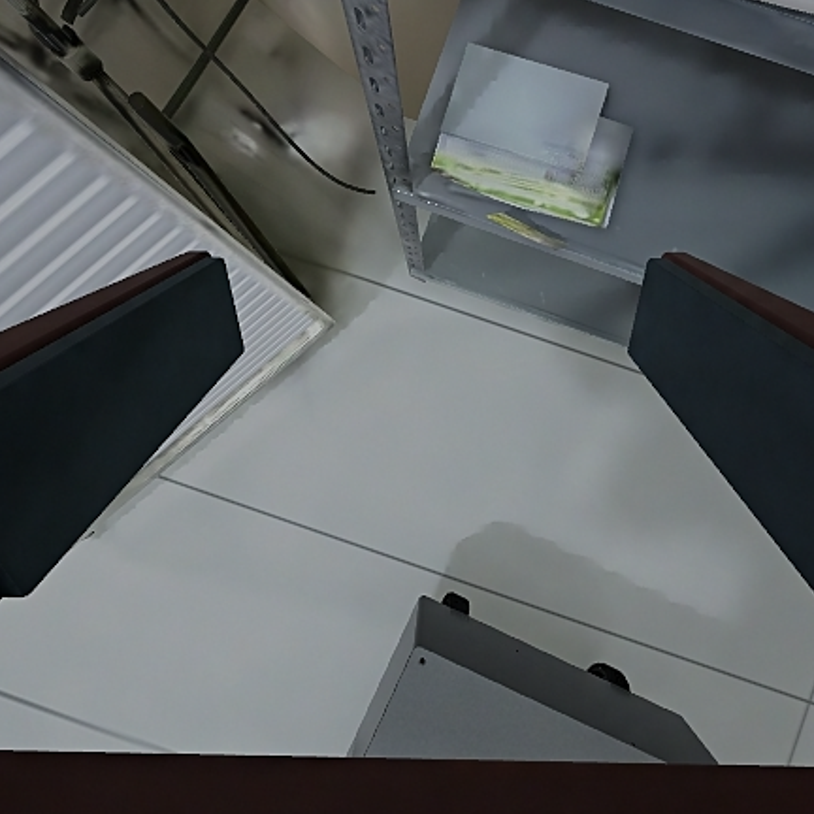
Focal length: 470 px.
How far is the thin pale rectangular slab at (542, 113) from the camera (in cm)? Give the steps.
Real span ≈ 19.3 cm
Opposite edges: (454, 87), (595, 129)
Span in pixels = √((595 - 454)² + (129 - 87)²) = 147 px
Distance from the camera = focal length · real span / span in pixels = 470 · 19.3 / 147 = 61.7 cm
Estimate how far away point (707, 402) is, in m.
0.067
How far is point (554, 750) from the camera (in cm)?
71.1
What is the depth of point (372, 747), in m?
0.713
